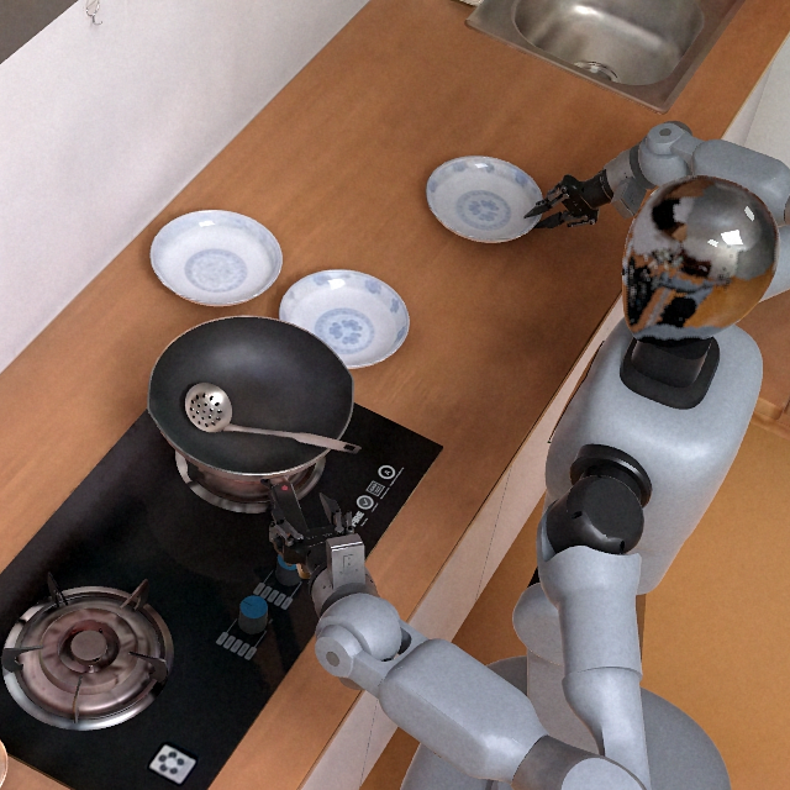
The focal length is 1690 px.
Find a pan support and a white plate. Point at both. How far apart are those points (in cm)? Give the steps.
Pan support: at (9, 664), depth ≈ 216.1 cm
White plate: at (465, 206), depth ≈ 288.7 cm
Gap in the image plane ≈ 85.2 cm
Depth gap = 288.7 − 216.1 = 72.6 cm
Distance = √(gap in the image plane² + depth gap²) = √(85.2² + 72.6²) = 111.9 cm
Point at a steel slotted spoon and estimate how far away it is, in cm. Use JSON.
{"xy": [226, 412], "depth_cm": 243.6}
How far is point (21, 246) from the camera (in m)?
2.384
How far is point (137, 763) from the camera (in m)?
2.138
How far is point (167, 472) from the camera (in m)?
2.427
